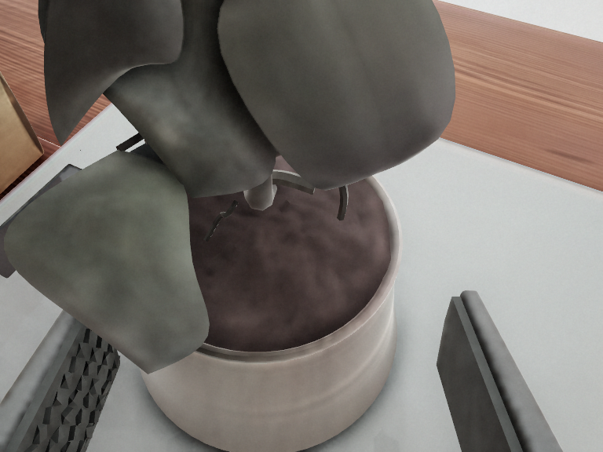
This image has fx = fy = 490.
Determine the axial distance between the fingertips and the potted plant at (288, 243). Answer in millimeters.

Estimated 21 mm.

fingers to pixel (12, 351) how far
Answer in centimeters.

About 11.5 cm.

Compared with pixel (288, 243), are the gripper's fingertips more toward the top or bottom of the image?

The gripper's fingertips are nearer the bottom of the image than pixel (288, 243).

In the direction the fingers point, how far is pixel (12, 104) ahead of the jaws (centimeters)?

13.9 cm.

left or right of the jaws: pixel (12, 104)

left

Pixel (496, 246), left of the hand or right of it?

Should be right.

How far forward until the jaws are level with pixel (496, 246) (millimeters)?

81 mm forward.

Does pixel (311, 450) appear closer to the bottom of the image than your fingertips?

Yes.

